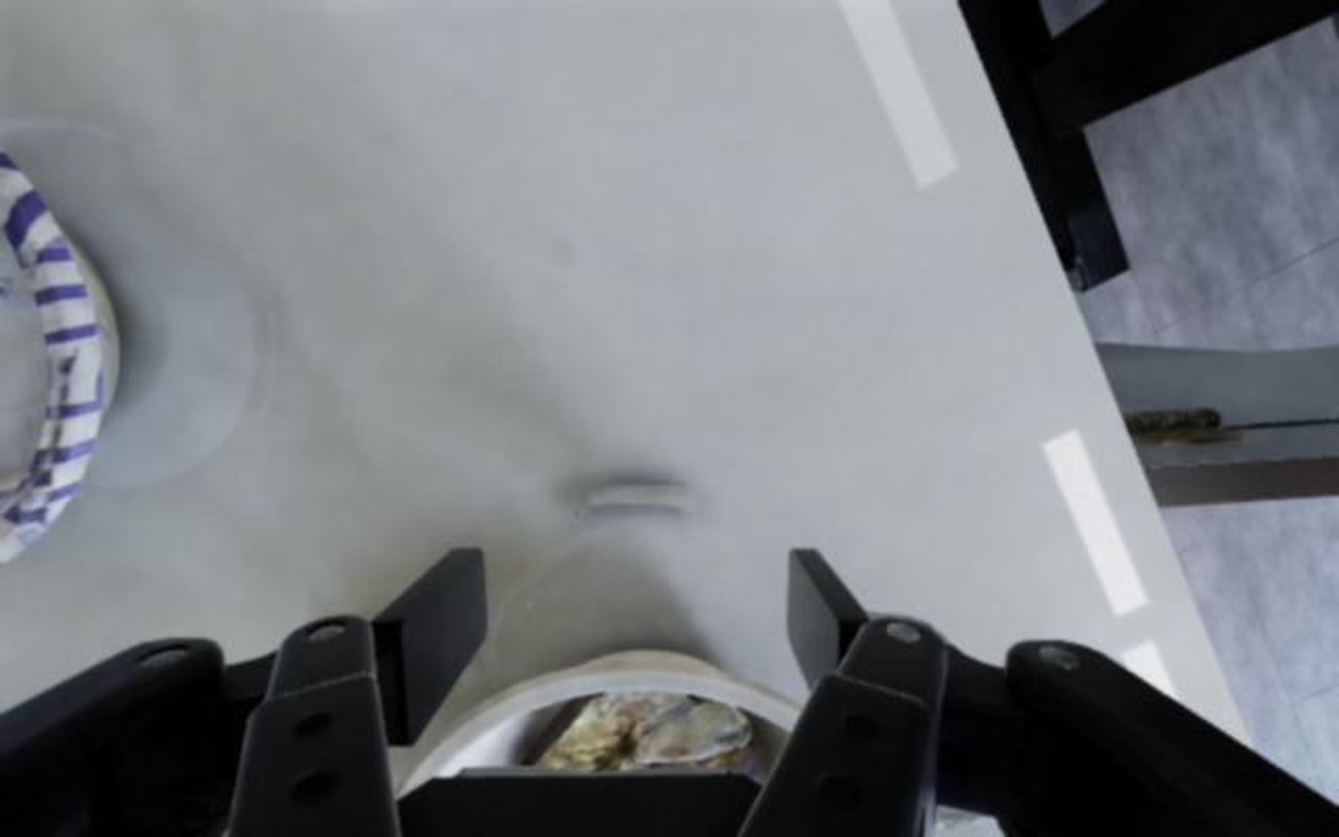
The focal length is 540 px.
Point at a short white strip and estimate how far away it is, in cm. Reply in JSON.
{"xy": [687, 501], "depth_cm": 17.9}
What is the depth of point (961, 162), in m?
0.172
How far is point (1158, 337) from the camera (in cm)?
104.5
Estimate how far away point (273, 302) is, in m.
0.178
